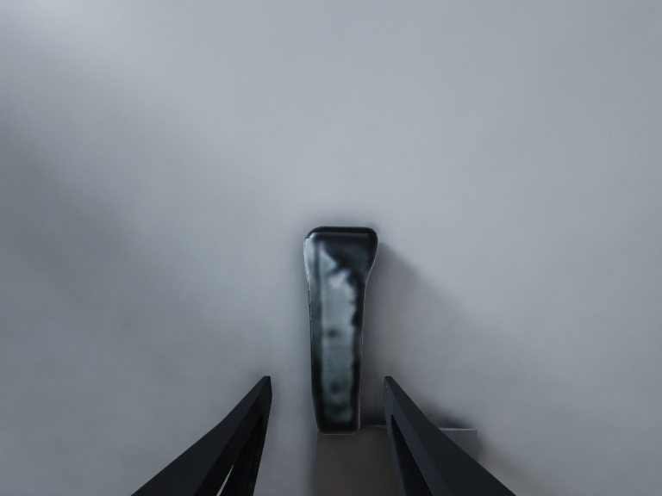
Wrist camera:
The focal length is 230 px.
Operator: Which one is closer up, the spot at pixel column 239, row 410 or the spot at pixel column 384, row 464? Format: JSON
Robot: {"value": "spot at pixel column 239, row 410"}
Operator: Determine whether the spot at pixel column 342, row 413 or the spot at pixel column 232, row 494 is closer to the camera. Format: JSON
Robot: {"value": "spot at pixel column 232, row 494"}
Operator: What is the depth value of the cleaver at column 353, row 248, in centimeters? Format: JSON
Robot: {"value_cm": 9.8}
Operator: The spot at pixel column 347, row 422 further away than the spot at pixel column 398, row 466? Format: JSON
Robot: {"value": true}
